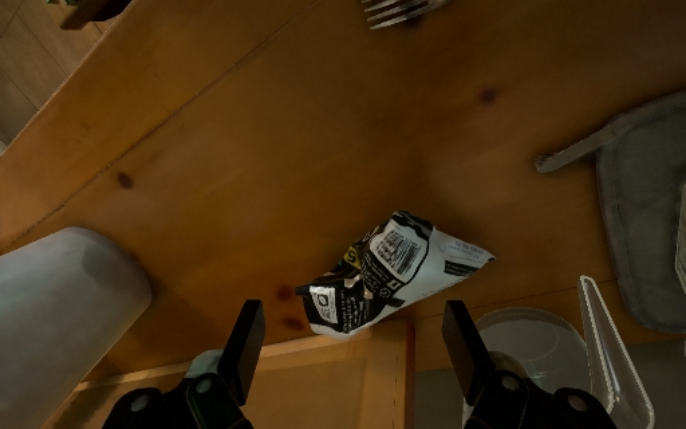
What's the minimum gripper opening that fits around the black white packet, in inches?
2.6
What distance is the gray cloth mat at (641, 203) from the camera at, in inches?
8.7
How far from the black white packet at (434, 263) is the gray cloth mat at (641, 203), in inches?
6.1
